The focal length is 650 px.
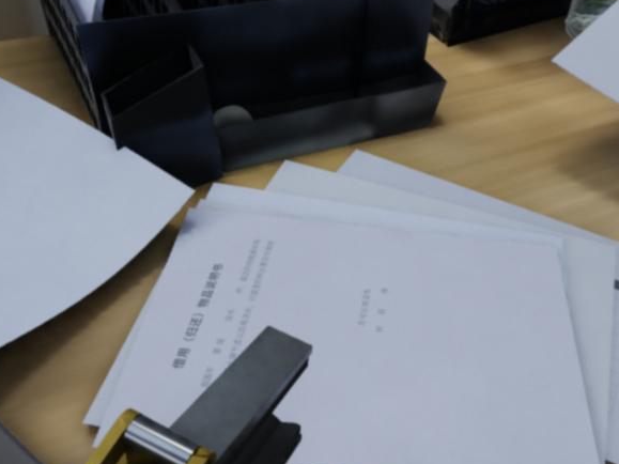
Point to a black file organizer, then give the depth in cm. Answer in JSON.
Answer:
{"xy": [146, 92], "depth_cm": 54.6}

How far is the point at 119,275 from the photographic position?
1.619 feet

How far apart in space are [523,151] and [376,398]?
0.33m

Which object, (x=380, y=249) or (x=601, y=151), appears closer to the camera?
(x=380, y=249)

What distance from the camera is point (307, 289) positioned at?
47.1 centimetres

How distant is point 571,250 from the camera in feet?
1.69

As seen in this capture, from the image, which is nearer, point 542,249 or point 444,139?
point 542,249

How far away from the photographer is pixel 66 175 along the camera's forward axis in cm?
51.6

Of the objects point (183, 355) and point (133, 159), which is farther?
point (133, 159)

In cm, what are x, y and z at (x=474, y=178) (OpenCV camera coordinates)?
(15.2, -5.0, 59.0)

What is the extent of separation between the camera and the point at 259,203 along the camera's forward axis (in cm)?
54.6

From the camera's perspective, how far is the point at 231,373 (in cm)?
24.9

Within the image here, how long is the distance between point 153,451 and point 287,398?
21.2 cm

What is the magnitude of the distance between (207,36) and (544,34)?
18.75 inches

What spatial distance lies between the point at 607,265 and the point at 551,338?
0.11 meters

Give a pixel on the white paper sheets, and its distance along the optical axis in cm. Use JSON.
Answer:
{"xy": [585, 261], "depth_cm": 50.6}

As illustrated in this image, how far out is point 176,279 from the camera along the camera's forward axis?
47.6 centimetres

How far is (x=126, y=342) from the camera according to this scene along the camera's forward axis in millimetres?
438

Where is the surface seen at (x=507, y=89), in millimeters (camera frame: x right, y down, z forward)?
(220, -159, 708)
